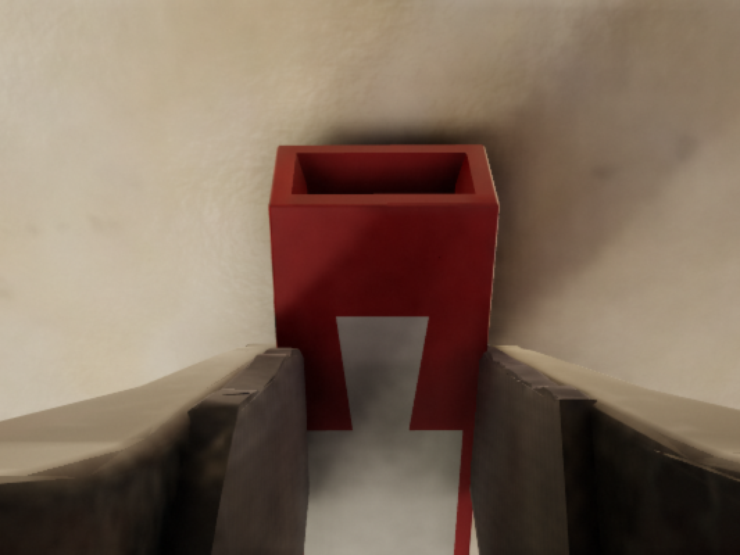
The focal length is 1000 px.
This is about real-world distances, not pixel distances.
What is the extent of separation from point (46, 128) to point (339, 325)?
1.50 inches

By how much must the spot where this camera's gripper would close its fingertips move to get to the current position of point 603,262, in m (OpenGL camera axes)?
(0.026, 0.008, -0.009)

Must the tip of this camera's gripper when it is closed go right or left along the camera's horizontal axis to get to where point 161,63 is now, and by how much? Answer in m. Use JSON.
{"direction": "left", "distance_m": 0.022}

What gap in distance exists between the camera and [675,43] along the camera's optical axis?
10.0 cm

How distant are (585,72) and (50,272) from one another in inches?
2.49

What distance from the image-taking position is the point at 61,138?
10.5 cm

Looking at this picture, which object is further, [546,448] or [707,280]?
[707,280]

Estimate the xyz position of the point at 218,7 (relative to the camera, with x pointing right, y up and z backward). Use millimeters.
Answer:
(-15, 26, -98)

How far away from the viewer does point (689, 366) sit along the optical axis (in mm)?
123

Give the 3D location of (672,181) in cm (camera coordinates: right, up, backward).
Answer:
(3.3, 1.0, -10.9)

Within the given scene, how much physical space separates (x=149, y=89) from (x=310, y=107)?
0.017 metres

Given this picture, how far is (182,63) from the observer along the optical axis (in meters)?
0.101

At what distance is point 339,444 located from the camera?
104 mm

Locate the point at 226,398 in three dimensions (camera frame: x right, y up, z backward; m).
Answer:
(-0.009, -0.008, -0.063)

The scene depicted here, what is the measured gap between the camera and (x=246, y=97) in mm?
103

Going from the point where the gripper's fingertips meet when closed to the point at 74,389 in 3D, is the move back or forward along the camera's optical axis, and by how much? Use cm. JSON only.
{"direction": "forward", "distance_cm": 1.9}

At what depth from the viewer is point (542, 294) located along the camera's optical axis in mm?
117

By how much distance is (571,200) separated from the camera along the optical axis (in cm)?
11.0

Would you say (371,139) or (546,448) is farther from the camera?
(371,139)

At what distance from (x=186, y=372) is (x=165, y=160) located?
0.036 metres

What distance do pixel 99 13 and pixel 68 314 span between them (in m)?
0.038

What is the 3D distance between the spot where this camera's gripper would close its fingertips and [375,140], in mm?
20

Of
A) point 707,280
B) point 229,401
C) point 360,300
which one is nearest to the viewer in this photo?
point 229,401

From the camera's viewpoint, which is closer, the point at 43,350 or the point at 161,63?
the point at 161,63

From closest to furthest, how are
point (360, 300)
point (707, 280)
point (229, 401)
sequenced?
point (229, 401) < point (360, 300) < point (707, 280)

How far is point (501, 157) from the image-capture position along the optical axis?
10.7 cm

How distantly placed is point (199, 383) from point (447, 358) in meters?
0.033
